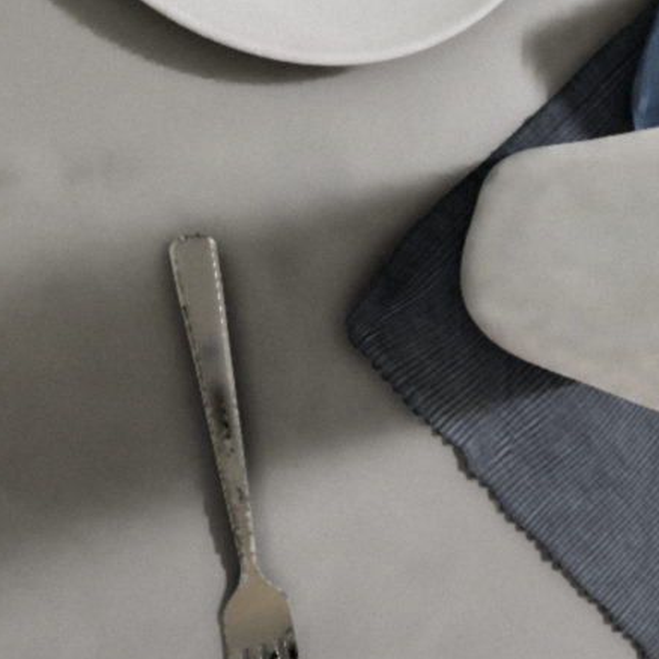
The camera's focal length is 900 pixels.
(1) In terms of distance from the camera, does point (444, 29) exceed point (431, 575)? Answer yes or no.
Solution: no
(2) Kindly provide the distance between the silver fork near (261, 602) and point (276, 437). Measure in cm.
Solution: 6.1 cm
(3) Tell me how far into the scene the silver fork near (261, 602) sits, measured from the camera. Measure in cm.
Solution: 34.9 cm
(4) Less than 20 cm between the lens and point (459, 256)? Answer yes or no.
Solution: no
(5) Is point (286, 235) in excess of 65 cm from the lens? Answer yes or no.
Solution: no
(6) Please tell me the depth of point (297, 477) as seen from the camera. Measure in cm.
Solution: 35.0 cm
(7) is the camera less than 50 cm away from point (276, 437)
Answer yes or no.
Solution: yes
